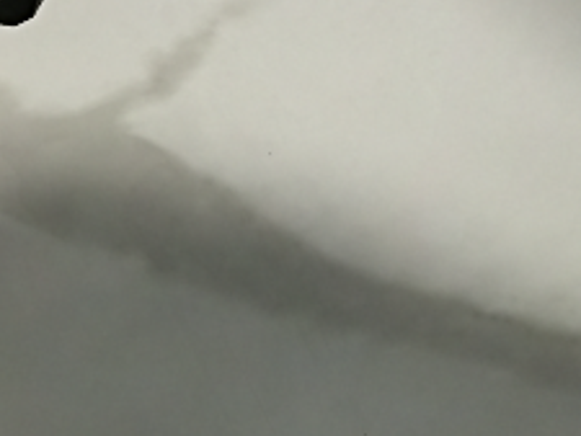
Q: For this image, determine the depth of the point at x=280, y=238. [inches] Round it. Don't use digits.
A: thirty-nine inches
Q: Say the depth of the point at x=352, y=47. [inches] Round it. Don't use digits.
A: forty-one inches
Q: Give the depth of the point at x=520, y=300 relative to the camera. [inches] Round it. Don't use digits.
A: thirty-nine inches
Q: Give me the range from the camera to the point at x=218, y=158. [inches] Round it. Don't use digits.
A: forty inches
